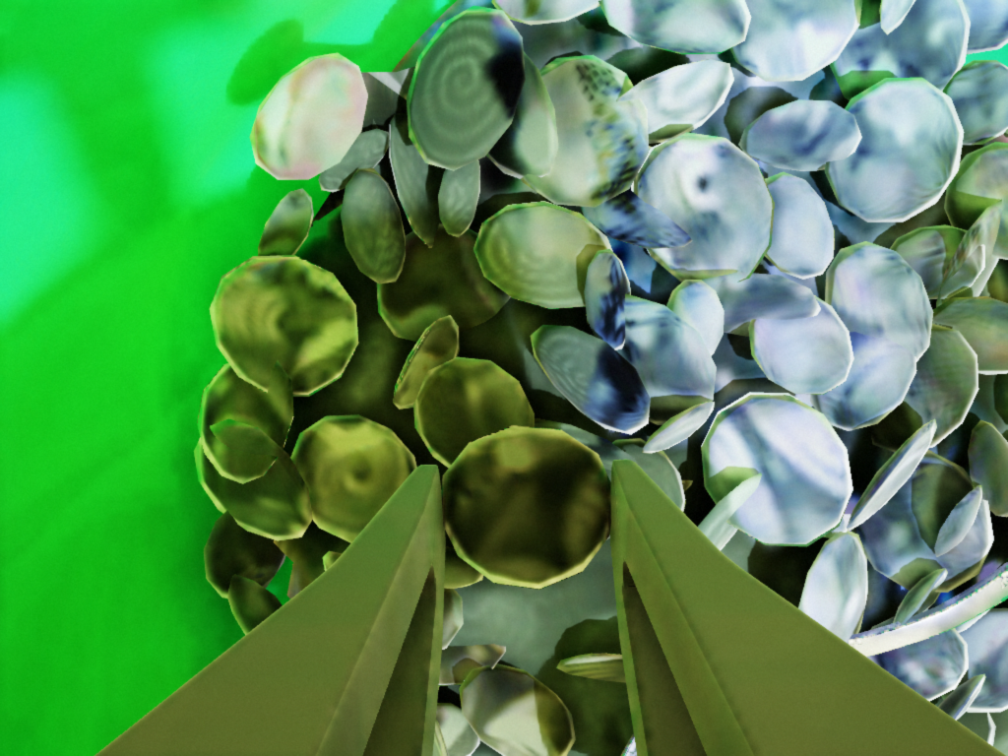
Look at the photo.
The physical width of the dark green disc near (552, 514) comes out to 1.0in.
